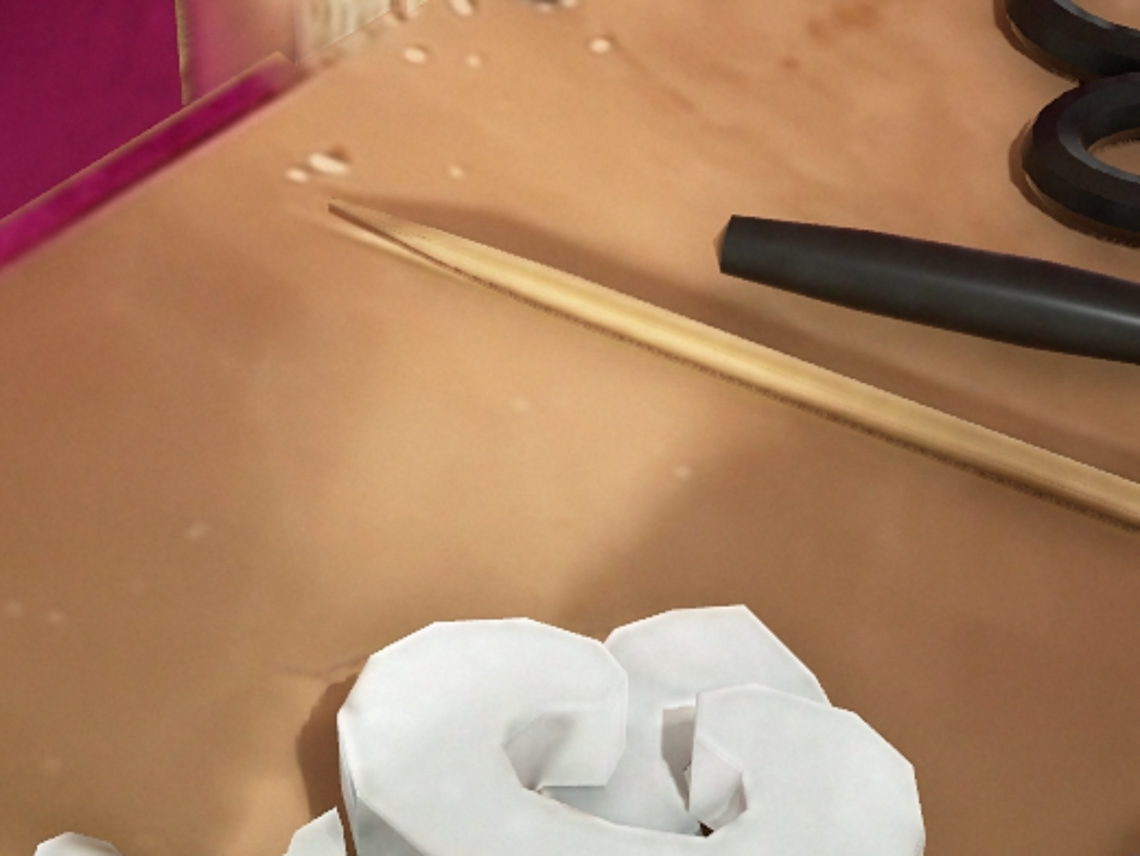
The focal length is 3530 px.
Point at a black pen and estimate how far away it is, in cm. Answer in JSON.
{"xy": [1110, 333], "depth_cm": 45.2}
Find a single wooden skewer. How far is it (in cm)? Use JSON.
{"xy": [589, 303], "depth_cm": 46.1}
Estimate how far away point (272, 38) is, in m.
0.502
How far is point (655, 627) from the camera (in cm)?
41.0
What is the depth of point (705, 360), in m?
0.456
